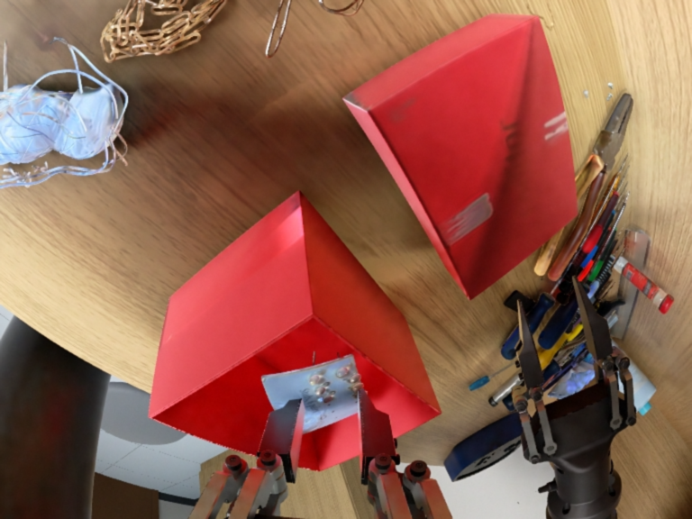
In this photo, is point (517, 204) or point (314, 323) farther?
point (314, 323)

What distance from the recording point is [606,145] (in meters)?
0.177

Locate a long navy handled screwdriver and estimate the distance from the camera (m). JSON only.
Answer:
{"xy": [535, 314], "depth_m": 0.266}

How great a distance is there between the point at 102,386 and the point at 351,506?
131.2 cm

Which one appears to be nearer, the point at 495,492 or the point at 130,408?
the point at 130,408

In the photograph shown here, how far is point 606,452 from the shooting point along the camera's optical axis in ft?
0.481

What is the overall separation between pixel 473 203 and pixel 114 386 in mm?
837

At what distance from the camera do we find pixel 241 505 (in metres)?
0.075

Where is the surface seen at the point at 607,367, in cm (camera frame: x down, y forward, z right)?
(7.0, 15.1, 17.1)

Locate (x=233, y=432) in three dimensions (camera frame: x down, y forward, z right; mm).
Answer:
(90, 142, -58)

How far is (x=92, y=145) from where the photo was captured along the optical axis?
9.3 centimetres

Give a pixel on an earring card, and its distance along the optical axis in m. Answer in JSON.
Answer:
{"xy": [337, 402], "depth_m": 0.163}

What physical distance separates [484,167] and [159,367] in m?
0.172

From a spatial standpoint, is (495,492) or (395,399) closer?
(395,399)

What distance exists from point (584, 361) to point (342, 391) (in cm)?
55.9

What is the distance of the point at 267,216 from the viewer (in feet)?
0.497

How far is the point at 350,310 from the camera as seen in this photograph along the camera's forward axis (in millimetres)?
123

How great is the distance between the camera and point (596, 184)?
200mm

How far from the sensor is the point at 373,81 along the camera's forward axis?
0.124 m
